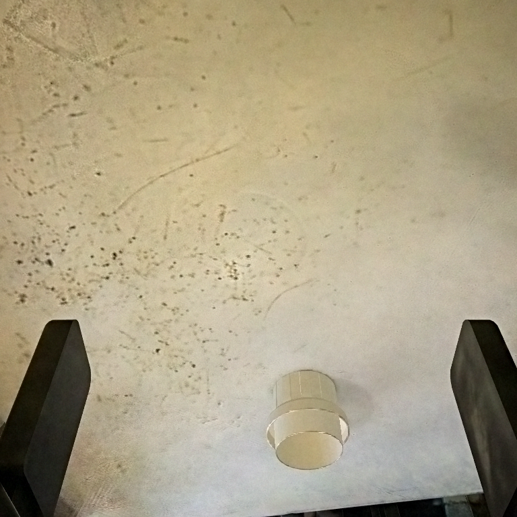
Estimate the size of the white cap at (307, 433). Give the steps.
Actual size: about 8.6 cm
Endpoints: (307, 371), (307, 469)
Size in pixels = 469 - 371 = 98 px
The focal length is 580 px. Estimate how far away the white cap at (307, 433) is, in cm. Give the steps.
Distance from the camera = focal length * actual size / size in pixels = 580 * 8.6 / 98 = 50.9 cm
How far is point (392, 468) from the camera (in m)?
0.622
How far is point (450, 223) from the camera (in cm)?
42.5
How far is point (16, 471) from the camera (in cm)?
9.9
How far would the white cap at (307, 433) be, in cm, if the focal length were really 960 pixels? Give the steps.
Distance from the camera = focal length * actual size / size in pixels = 960 * 8.6 / 98 = 84.2 cm
